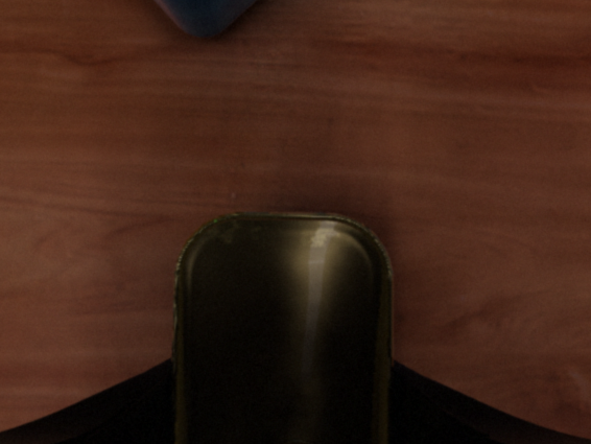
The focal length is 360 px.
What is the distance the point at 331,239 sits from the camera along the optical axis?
8.9 cm

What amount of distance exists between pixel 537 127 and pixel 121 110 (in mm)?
165

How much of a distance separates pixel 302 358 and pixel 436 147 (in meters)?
0.10

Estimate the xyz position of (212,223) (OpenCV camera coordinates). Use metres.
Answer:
(-0.020, 0.000, 0.087)

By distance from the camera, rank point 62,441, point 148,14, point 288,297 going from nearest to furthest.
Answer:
point 62,441, point 288,297, point 148,14

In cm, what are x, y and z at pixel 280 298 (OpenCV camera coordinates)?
(-0.4, 1.9, 9.0)

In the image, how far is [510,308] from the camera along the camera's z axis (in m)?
0.14

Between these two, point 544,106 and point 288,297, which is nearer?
point 288,297

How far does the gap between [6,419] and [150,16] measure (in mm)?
168

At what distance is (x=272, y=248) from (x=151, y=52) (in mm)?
102

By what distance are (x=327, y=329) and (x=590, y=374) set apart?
0.13 m

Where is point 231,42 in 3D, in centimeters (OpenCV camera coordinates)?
(-2.5, -7.1, 13.9)

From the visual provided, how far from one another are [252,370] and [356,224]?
45 mm

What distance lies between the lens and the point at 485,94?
143 millimetres

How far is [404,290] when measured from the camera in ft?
0.47

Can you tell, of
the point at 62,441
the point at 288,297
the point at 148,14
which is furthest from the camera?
the point at 148,14

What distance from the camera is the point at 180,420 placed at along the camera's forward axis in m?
0.09

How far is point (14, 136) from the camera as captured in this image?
137mm

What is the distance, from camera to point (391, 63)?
5.57 inches

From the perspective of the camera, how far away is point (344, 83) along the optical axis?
0.14 m

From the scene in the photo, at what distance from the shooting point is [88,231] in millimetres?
138

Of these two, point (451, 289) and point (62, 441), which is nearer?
point (62, 441)

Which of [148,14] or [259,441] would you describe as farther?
[148,14]
